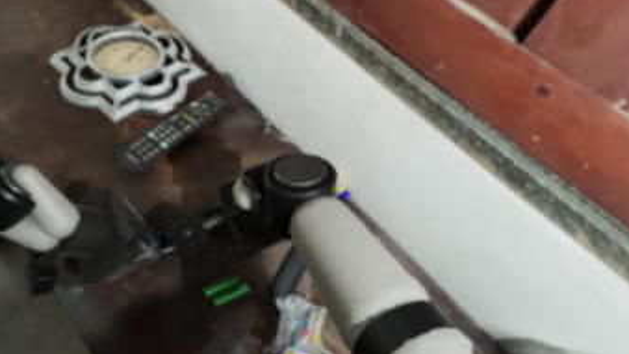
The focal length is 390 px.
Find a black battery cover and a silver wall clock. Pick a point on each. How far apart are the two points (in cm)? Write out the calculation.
Black battery cover: pixel (286, 277), depth ≈ 56.3 cm
Silver wall clock: pixel (121, 60), depth ≈ 72.7 cm
Gap in the image plane ≈ 47.4 cm
Depth gap = 72.7 − 56.3 = 16.4 cm
Straight-line distance = √(gap in the image plane² + depth gap²) = √(47.4² + 16.4²) = 50.2 cm
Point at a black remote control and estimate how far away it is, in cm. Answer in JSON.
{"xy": [179, 132], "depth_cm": 64.9}
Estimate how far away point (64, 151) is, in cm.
62.7
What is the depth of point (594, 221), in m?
0.386
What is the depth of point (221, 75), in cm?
78.3
